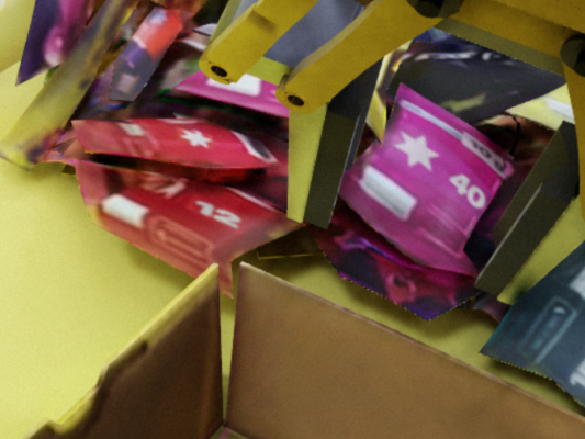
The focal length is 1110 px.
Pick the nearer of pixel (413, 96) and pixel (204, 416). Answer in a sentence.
Pixel (204, 416) is the nearer one.
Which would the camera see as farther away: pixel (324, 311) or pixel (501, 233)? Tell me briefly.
Probably pixel (501, 233).
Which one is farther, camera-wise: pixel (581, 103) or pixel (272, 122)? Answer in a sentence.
It's pixel (272, 122).
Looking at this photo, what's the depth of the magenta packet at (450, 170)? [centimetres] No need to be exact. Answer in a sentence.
The magenta packet at (450, 170) sits about 33 cm away.
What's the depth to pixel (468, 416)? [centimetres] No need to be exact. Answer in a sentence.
It's about 26 cm away.
